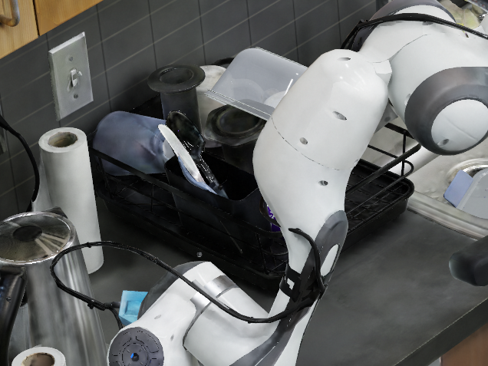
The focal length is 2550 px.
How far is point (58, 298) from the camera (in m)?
3.208
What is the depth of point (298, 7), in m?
3.904
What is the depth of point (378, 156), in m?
3.906
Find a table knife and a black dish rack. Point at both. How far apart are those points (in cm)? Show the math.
Table knife: pixel (168, 132), depth ≈ 343.7 cm
Black dish rack: pixel (152, 179), depth ≈ 352.0 cm
Offset in the image plane ≈ 6.6 cm
Depth offset = 352.0 − 343.7 = 8.3 cm
Distance = √(offset in the image plane² + depth offset²) = √(6.6² + 8.3²) = 10.6 cm
